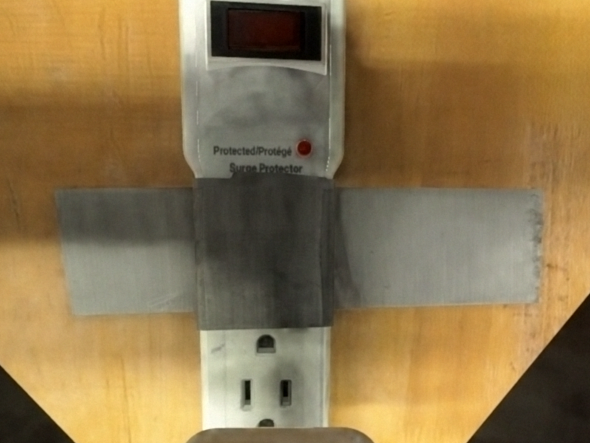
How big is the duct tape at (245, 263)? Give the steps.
Real span ≈ 18.9 cm
Opposite edges: (62, 256), (541, 241)
Span in pixels = sqrt((541 - 62)^2 + (256 - 241)^2) = 479 px
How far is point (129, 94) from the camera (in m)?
0.13
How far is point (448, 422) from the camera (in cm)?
15.1
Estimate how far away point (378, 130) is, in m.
0.14
